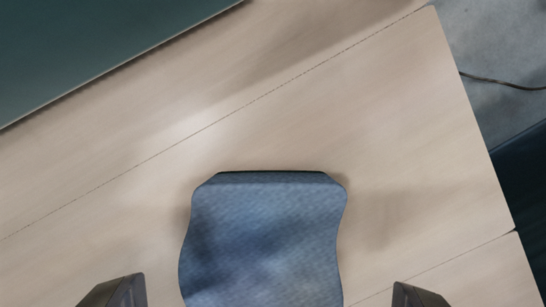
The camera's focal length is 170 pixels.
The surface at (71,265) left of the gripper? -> Yes
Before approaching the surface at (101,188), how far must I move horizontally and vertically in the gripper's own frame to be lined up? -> Go 10.2 centimetres left and 4.2 centimetres up.
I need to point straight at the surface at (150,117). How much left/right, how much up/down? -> Adjust 6.9 centimetres left and 8.5 centimetres up.
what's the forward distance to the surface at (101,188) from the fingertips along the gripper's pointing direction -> I'd say 2.6 centimetres.
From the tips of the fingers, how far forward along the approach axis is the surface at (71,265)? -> Approx. 2.6 centimetres.
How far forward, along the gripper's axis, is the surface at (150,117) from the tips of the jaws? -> Roughly 2.6 centimetres.
